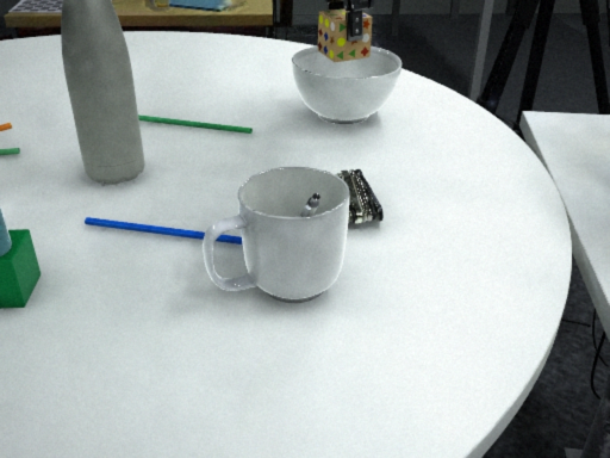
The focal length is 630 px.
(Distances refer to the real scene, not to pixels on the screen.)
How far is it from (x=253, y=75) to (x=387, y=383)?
714 mm

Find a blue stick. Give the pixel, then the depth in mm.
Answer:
(172, 233), 636 mm

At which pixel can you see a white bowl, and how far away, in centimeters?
[340, 87], 81.8 centimeters

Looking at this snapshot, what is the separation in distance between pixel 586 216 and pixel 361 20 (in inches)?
14.34

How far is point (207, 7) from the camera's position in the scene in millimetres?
1439

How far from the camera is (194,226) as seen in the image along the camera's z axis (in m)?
0.66

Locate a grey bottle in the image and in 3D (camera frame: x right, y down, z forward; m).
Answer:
(104, 63), at (-0.208, -0.171, 0.655)

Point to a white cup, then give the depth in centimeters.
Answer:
(275,203), 57.0 centimeters

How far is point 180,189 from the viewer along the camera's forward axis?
725mm

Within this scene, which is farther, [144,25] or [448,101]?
[144,25]

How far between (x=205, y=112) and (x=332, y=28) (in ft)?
0.75

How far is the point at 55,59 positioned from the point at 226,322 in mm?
811

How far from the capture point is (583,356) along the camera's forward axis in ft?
5.08

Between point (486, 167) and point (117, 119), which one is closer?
point (117, 119)

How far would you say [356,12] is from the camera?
2.616ft

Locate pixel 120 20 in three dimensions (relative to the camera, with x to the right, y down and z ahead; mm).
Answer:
(-409, -462, 1403)

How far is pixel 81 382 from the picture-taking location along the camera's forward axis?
1.543ft

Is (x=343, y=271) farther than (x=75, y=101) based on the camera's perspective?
No

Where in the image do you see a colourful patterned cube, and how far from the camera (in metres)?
[337,31], 0.814 metres

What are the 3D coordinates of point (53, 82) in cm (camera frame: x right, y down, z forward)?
(-40.9, -23.7, 102.5)

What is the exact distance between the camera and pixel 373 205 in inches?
25.97

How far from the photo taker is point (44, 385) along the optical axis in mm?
467
